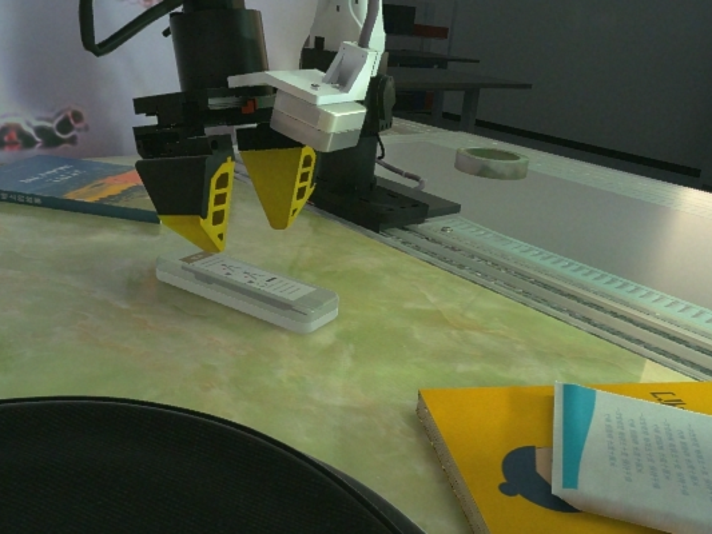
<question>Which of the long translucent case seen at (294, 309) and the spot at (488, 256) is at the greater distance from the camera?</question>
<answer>The spot at (488, 256), I'd say.</answer>
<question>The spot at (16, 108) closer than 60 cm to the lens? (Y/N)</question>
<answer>N</answer>
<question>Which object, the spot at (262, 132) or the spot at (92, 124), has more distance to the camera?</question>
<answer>The more distant is the spot at (92, 124).</answer>
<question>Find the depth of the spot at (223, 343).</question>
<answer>39.7 cm or so.</answer>
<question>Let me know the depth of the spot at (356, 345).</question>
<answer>Close to 41.0 cm.</answer>
